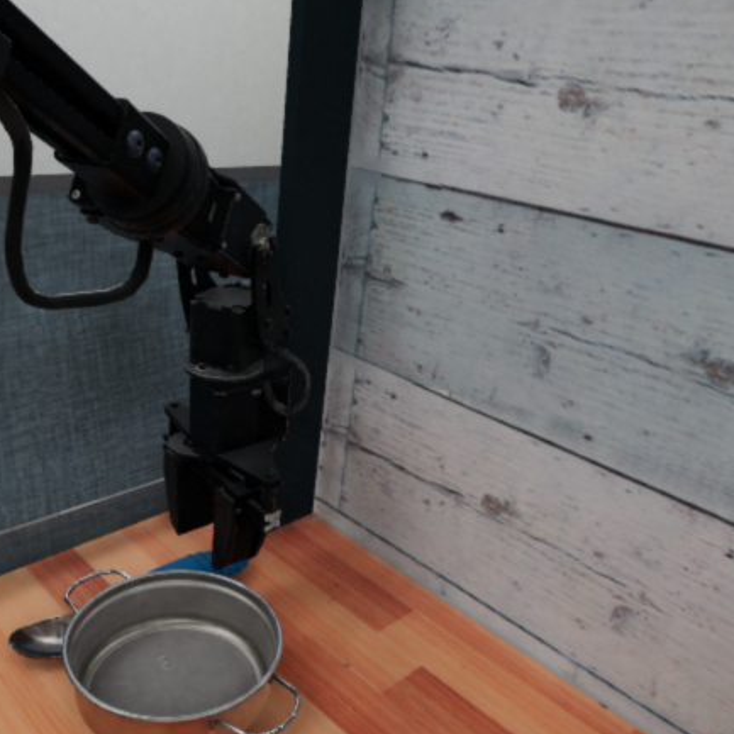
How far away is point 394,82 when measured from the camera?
1.323 feet

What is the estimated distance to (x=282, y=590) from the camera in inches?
17.33

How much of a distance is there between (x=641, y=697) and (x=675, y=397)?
14.7 centimetres

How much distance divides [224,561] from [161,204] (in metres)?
0.202

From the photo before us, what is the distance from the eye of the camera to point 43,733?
329 mm

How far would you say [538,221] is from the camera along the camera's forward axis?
0.362m

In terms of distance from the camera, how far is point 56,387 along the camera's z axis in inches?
18.24

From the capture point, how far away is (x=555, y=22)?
33.9 cm

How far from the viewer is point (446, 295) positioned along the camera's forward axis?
1.333ft

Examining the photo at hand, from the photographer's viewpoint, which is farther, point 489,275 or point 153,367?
point 153,367

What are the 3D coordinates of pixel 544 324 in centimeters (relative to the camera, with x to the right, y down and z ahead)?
(8.2, -1.9, 37.0)

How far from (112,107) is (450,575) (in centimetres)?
30.6

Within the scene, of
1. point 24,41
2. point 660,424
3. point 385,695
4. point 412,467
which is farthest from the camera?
point 412,467

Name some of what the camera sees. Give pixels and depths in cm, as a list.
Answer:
- silver metal container [143, 661]: 37.4 cm

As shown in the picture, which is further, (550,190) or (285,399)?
(285,399)

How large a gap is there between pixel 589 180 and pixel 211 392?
199mm

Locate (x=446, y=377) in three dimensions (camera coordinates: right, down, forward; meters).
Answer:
(0.042, 0.006, 0.417)

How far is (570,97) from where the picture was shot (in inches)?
13.40
